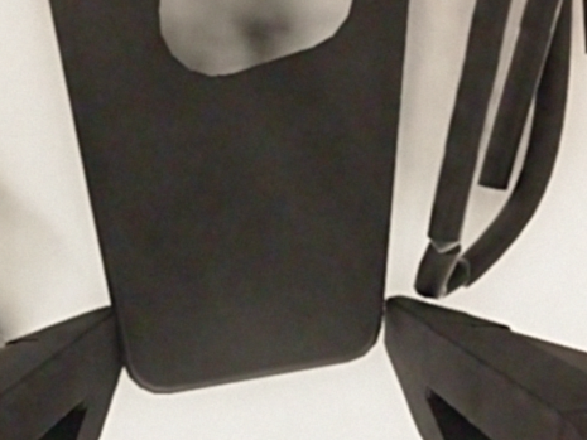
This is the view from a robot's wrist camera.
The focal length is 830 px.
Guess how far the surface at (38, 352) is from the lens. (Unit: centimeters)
around 12.6 cm

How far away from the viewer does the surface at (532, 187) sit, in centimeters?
around 15.9 cm

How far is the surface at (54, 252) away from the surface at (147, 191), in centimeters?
around 4.7 cm

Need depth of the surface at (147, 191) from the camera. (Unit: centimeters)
around 15.3 cm

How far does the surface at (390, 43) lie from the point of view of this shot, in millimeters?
around 151 mm

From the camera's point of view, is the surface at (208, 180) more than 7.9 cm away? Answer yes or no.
yes

